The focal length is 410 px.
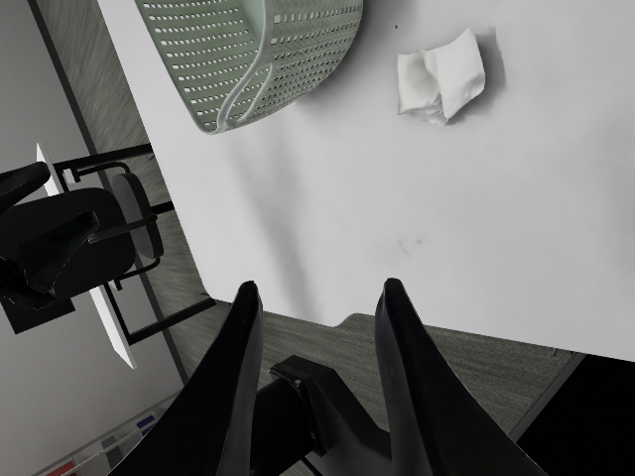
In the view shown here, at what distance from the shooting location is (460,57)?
221 mm

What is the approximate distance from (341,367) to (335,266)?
1710 millimetres

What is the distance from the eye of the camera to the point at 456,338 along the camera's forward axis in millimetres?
1349

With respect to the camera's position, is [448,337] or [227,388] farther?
[448,337]

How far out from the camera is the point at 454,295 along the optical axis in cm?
30.4

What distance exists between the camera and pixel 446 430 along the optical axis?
0.082m

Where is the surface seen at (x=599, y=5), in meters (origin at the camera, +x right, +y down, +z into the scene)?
(0.125, -0.103, 0.182)

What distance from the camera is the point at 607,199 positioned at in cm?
20.5

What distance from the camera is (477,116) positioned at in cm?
24.3

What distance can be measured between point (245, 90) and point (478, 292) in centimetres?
25.0

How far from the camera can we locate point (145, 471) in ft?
0.244

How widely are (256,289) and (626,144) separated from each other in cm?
18.6

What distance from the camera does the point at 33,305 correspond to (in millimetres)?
363

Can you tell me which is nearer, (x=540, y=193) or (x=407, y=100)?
(x=540, y=193)

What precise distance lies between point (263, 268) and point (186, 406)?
457 mm

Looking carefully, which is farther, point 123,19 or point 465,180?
point 123,19

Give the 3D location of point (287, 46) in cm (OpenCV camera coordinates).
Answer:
(-1.7, -11.0, 23.5)
